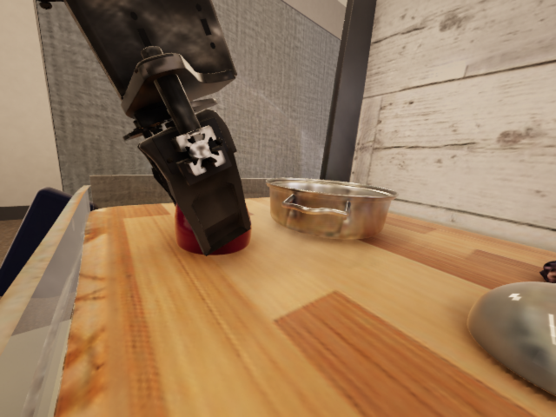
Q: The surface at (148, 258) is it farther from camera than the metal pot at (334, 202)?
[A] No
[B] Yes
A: A
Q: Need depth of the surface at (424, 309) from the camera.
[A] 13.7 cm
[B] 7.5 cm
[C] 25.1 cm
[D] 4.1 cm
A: B
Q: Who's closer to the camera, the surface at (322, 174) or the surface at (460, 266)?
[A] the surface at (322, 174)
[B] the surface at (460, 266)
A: B
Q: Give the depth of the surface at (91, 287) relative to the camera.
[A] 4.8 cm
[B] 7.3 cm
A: B
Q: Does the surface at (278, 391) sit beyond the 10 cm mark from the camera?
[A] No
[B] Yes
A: A
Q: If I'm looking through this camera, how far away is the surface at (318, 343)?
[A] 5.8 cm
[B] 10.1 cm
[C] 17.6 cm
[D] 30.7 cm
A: A
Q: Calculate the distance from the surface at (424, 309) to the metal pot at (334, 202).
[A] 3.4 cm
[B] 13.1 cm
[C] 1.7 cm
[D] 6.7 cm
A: D
